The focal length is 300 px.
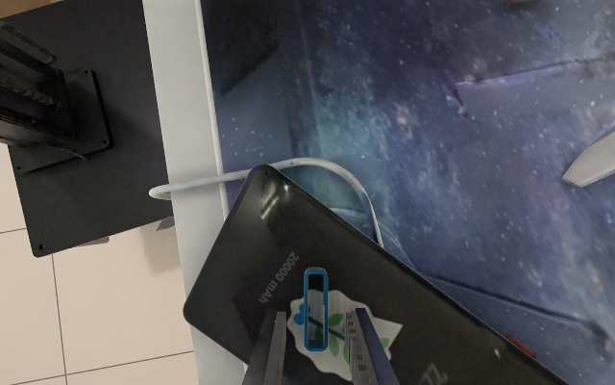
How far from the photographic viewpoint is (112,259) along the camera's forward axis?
2.959 ft

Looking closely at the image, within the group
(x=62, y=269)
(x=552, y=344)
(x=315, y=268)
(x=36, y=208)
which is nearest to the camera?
(x=315, y=268)

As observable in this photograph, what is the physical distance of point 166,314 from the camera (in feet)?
2.915

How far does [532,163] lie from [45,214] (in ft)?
2.512

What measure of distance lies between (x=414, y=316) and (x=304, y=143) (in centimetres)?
9.9

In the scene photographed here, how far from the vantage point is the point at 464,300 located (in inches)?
6.12

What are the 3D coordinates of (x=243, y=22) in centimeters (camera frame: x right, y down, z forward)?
(-3.6, -9.6, 16.8)

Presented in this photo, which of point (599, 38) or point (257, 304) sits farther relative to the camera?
point (599, 38)

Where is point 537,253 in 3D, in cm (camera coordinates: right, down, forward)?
(12.2, 3.2, 15.7)

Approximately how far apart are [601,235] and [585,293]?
32mm

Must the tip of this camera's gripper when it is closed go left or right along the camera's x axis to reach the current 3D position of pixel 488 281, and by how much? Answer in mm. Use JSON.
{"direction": "right", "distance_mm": 92}

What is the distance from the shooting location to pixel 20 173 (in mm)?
589

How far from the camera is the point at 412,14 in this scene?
6.60 inches

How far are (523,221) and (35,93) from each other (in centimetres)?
68.0

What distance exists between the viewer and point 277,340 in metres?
0.088

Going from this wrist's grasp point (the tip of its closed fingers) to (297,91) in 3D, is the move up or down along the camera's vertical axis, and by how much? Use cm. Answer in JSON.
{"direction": "up", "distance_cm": 10.3}

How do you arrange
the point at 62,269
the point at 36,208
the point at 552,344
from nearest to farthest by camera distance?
the point at 552,344 → the point at 36,208 → the point at 62,269

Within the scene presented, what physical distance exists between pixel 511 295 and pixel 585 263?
0.043 m

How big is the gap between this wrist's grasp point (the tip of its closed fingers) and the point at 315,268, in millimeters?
23

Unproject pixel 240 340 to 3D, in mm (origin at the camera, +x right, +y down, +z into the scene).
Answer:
(-28, 61, 123)

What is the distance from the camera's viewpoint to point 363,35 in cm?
16.7

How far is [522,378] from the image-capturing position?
0.121 m

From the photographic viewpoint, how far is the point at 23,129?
1.508 feet

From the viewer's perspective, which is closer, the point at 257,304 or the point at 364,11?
the point at 257,304

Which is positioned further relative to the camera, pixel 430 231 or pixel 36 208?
pixel 36 208

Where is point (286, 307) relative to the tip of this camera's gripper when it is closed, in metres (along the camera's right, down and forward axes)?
(-0.012, 0.001, 0.018)

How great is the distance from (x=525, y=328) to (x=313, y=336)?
4.54 inches
